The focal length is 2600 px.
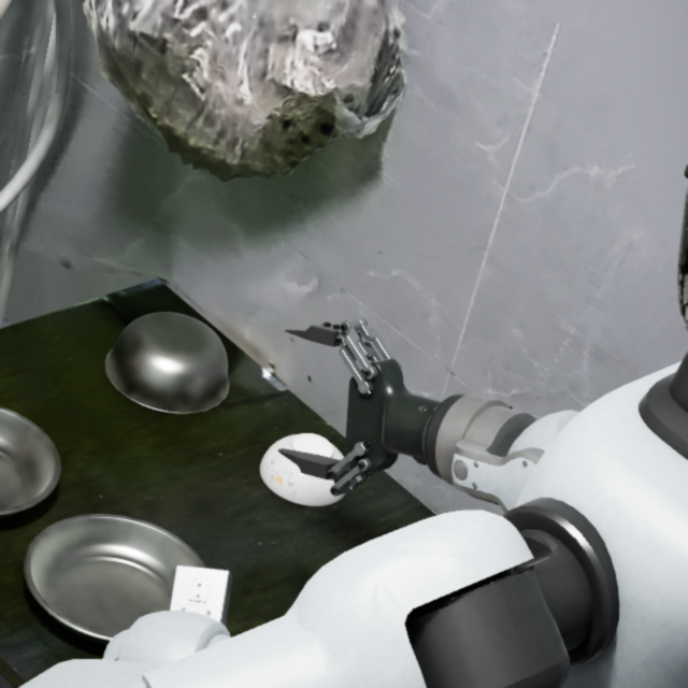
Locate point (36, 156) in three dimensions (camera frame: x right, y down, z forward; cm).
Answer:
(-32.2, -19.6, 271.6)

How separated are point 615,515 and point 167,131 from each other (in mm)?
912

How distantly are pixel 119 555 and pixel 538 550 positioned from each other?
0.82m

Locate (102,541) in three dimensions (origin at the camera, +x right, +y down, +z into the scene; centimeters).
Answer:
(-21.6, 17.7, 232.5)

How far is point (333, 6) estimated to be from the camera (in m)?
2.23

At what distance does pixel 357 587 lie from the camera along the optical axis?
4.894 feet

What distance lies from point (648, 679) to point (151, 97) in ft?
3.14

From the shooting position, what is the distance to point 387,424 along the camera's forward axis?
2070 millimetres

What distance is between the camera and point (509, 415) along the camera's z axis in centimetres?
200.9

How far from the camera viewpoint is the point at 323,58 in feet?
7.39

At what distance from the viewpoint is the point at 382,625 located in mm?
1485

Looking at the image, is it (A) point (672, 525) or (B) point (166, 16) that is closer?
(A) point (672, 525)

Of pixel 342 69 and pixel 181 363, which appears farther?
pixel 181 363

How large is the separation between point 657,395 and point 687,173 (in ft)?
0.47

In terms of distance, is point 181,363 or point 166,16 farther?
point 181,363

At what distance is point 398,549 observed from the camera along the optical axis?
1.50m

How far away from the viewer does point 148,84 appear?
7.702 ft

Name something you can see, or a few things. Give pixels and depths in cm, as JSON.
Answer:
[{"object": "steel bowl", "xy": [139, 362], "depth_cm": 251.0}, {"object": "white hose", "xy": [58, 108], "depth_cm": 269.2}]
